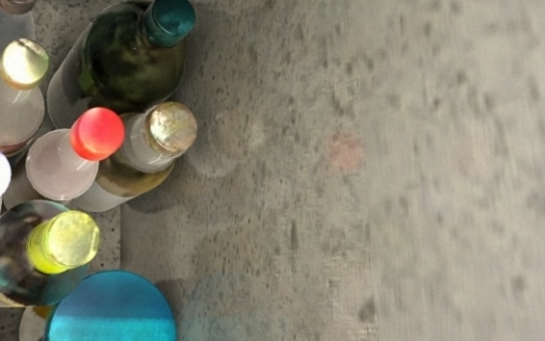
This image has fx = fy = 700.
* **lens-to-surface at (297, 313) distance:** 36.4 centimeters
* **the dark bottle at (8, 263) depth value:** 42.1 centimeters
* **shallower of the surface at (388, 31) and the surface at (464, 122):** The surface at (464, 122)
* **depth excess of the surface at (4, 215) over the surface at (7, 76):** 6.1 centimeters
